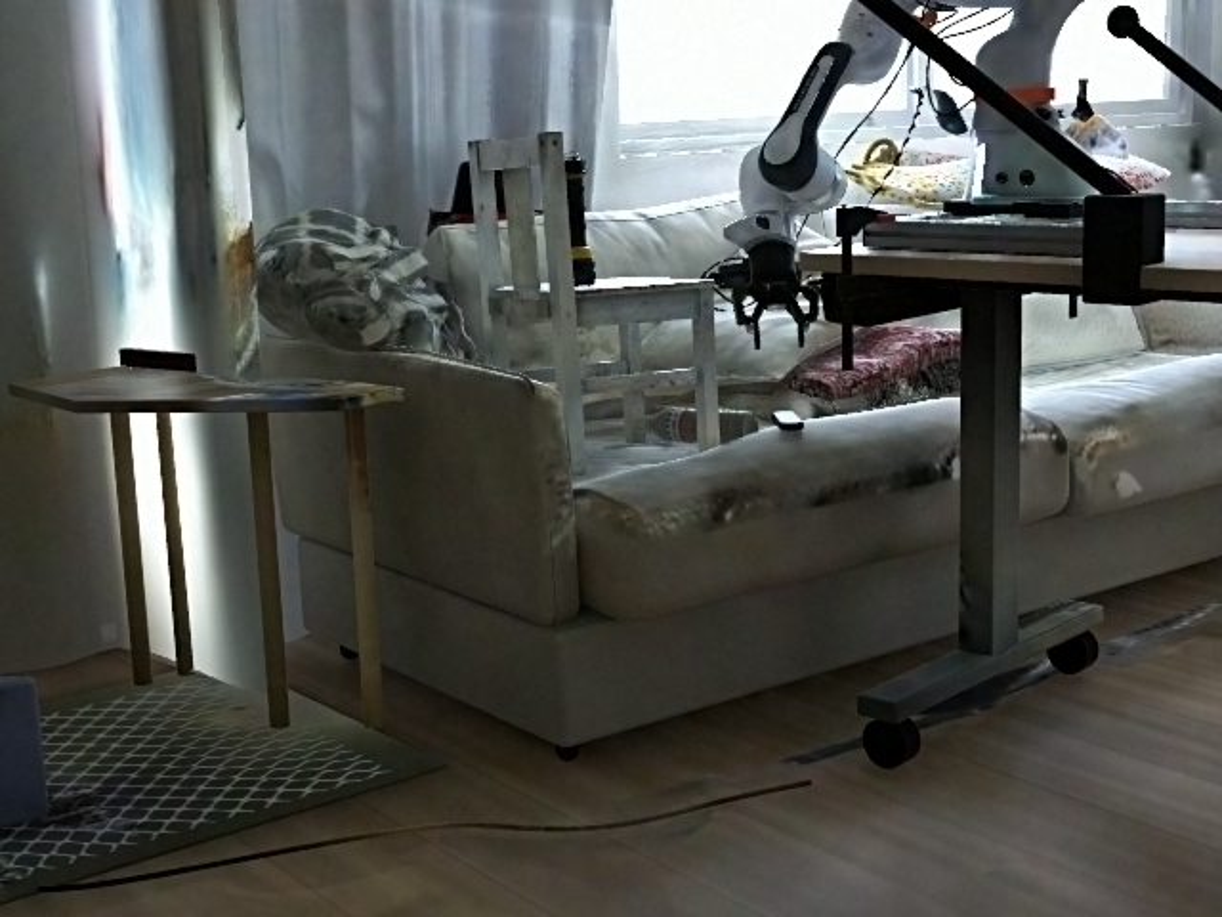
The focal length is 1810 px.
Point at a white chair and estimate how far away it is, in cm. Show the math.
Pixel: (552, 300)
Edge pixels: (483, 310), (713, 291)
Apparent span = sqrt((713 - 483)**2 + (310 - 291)**2) = 231 px
Real span ~ 38.0 cm
Depth = focal length * real span / apparent span = 1810 * 38.0 / 231 = 297.7 cm
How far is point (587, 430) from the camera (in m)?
3.36
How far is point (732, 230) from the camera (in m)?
2.94
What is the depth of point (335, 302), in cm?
274.9
